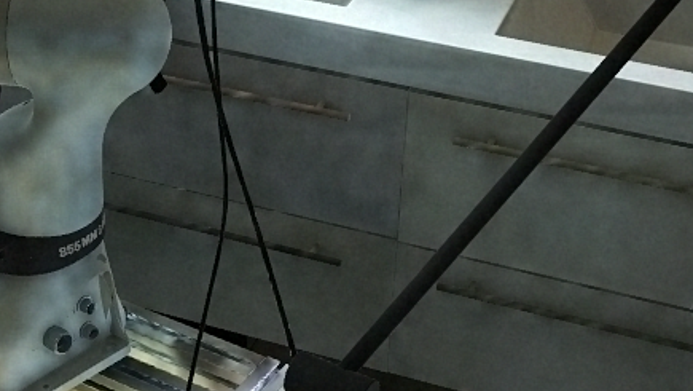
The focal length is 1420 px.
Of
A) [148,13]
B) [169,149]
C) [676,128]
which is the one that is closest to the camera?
[148,13]

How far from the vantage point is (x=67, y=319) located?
1343 mm

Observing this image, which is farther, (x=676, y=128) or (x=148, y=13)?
(x=676, y=128)

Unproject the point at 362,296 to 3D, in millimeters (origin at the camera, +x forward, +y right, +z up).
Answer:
(2008, 22, -141)

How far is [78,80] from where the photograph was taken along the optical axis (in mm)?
1211

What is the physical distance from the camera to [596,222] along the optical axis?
1.818m

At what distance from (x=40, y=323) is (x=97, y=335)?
84 millimetres

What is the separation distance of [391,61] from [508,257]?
31.2cm

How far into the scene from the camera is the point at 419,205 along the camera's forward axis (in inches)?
74.51

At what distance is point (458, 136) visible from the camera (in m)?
1.818

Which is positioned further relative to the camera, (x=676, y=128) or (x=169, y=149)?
(x=169, y=149)

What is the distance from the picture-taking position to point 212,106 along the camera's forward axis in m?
1.921

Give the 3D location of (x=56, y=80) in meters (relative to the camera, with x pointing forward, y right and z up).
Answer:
(1.213, -0.250, 0.099)

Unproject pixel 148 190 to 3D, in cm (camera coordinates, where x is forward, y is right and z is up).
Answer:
(204.1, -28.5, 0.7)

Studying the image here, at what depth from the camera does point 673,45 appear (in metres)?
2.050

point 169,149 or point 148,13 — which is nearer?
point 148,13

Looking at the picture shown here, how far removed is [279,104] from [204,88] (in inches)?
4.19

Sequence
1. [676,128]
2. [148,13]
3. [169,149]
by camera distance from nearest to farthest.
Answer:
[148,13] < [676,128] < [169,149]

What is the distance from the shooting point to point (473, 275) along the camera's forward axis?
1925mm

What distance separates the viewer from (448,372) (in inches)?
79.81

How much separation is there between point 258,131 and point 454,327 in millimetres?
386

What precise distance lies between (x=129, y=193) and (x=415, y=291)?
3.693 feet

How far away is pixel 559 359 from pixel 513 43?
45.9 cm
